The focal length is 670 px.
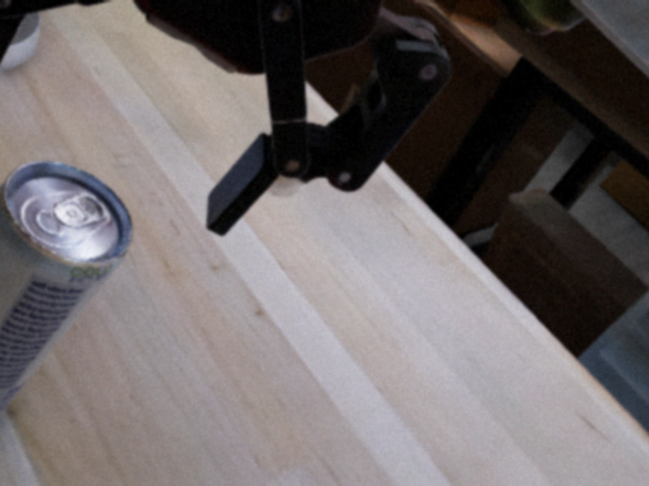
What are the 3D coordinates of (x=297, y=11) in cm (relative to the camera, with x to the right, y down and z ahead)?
(-0.8, -6.5, 18.6)

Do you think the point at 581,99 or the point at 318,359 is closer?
the point at 318,359

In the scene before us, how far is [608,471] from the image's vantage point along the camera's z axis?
45.5cm

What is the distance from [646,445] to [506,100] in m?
0.84

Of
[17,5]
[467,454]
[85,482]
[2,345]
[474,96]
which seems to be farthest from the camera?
[474,96]

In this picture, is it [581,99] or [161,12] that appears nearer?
[161,12]

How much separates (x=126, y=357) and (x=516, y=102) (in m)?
1.00

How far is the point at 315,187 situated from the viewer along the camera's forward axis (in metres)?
0.56

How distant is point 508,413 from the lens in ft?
1.50

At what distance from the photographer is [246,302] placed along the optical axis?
17.27 inches

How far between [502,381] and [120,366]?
0.27 metres

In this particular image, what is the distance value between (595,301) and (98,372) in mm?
1173

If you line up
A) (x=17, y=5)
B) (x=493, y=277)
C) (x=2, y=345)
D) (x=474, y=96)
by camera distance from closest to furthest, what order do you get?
(x=17, y=5), (x=2, y=345), (x=493, y=277), (x=474, y=96)

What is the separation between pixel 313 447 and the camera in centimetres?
38.0

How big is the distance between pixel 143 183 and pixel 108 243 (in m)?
0.23

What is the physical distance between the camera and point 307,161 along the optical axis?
228 millimetres

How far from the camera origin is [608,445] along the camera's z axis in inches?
18.62

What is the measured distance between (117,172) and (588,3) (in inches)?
16.54

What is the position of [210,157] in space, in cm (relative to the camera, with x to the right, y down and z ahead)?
(-9.1, -6.9, 53.4)

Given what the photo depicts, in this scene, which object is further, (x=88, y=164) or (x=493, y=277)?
(x=493, y=277)

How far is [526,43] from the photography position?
3.666 feet

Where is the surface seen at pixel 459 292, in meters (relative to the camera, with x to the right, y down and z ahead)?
(0.108, 0.039, 0.533)

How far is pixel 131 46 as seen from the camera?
1.989 ft
